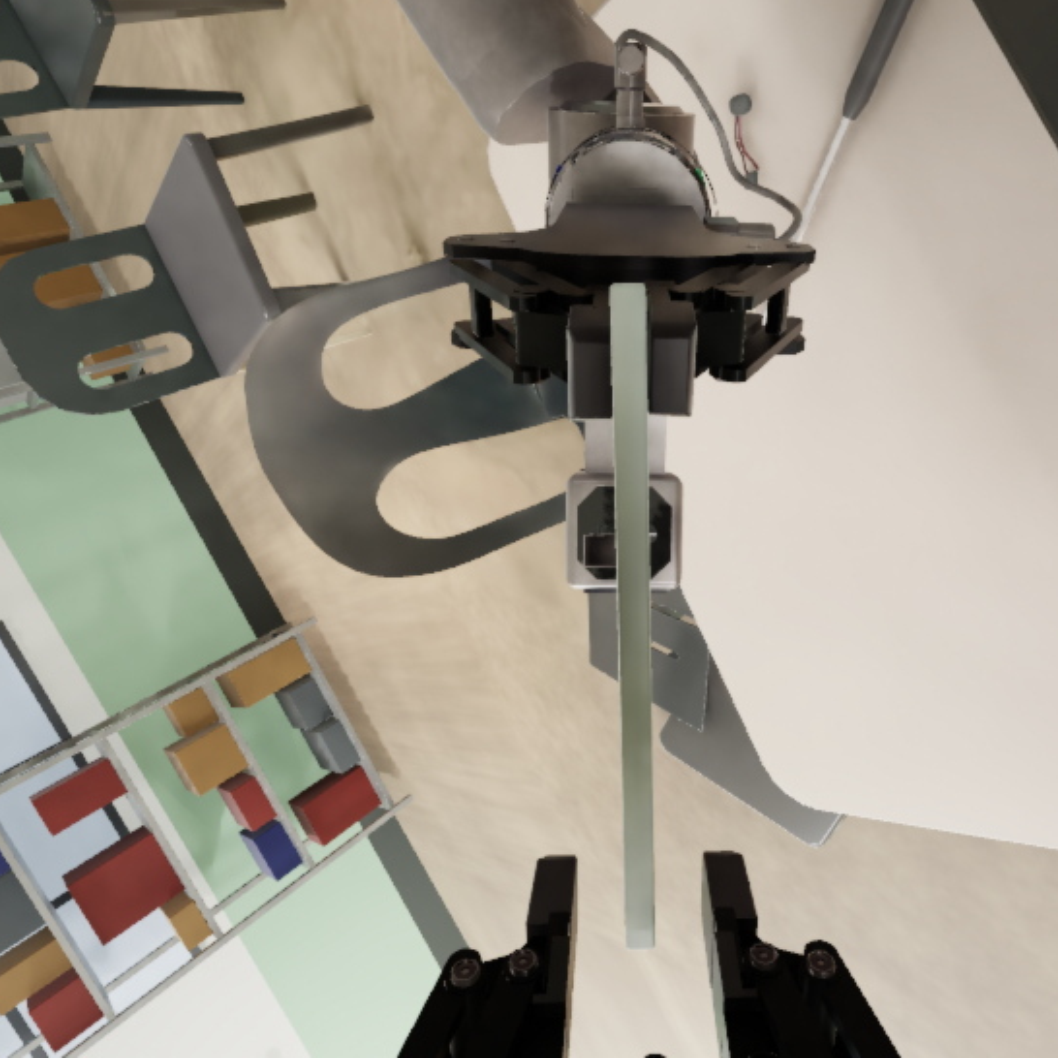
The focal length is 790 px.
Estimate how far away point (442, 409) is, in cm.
109.4
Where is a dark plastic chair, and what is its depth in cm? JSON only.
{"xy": [338, 514], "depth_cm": 101.5}
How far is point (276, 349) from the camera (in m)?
0.914
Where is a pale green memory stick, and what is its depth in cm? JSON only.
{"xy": [636, 838], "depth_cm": 15.3}
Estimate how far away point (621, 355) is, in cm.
13.3
